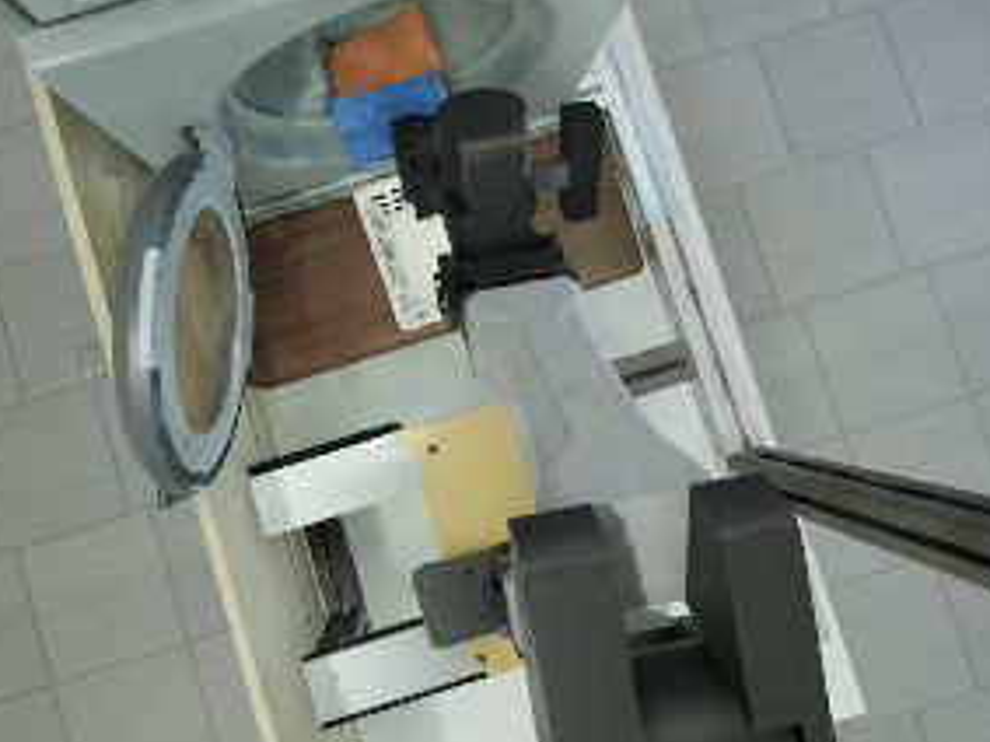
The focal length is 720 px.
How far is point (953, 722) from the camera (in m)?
1.566
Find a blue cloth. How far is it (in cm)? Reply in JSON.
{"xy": [414, 96], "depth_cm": 62.3}
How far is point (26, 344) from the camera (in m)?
1.605
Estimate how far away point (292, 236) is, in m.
0.751
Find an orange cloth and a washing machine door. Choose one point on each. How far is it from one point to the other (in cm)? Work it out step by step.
Orange cloth: pixel (411, 36), depth ≈ 62.6 cm
Washing machine door: pixel (211, 299), depth ≈ 53.7 cm
Gap in the image plane ≈ 27.5 cm
Depth gap = 62.6 − 53.7 = 8.9 cm
Distance = √(gap in the image plane² + depth gap²) = √(27.5² + 8.9²) = 28.9 cm
